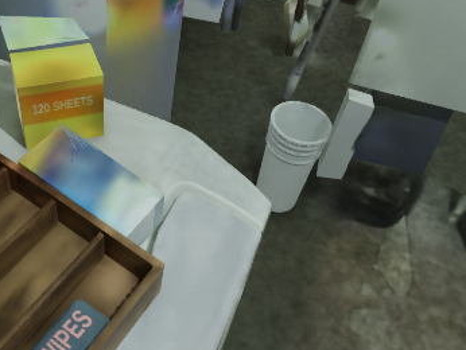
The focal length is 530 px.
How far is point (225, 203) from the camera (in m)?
0.730
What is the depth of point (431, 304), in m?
1.669
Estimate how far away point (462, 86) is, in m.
1.387
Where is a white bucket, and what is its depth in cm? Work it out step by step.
Location: (288, 121)
Edges: (265, 149), (313, 165)
Span in pixels = √((313 − 265)² + (165 − 149)²) = 51 px
True span ≈ 16.1 cm
Distance from the camera = focal length × true span / span in pixels = 530 × 16.1 / 51 = 167.3 cm
